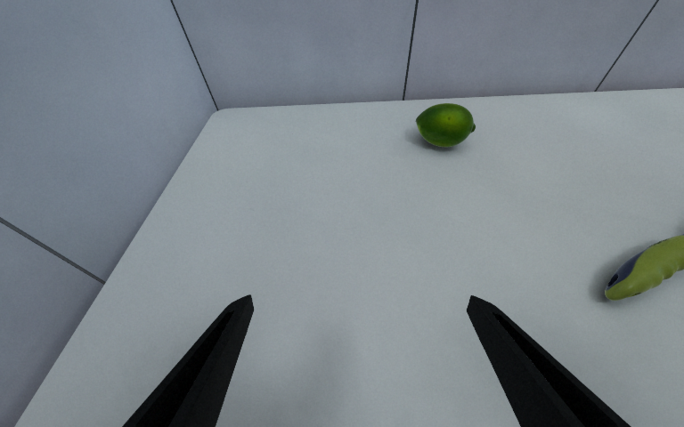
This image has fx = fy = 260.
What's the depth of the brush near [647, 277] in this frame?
about 23.6 centimetres

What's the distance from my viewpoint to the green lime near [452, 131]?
about 38.5 centimetres

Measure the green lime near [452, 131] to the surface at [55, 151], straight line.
about 47.0 centimetres

